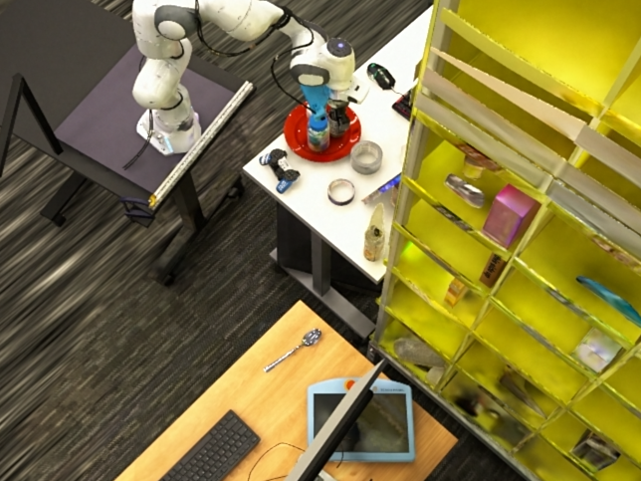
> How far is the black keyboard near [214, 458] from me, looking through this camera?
2.1 m
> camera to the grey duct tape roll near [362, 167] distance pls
2.4 m
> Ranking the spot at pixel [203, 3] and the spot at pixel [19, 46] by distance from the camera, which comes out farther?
the spot at pixel [19, 46]
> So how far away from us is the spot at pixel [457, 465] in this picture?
2.8 m
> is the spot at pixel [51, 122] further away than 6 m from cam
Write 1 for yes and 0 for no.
0
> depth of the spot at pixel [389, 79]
2.6 m
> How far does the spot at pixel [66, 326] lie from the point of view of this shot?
3.0 m
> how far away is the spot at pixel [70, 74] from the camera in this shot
2.7 m
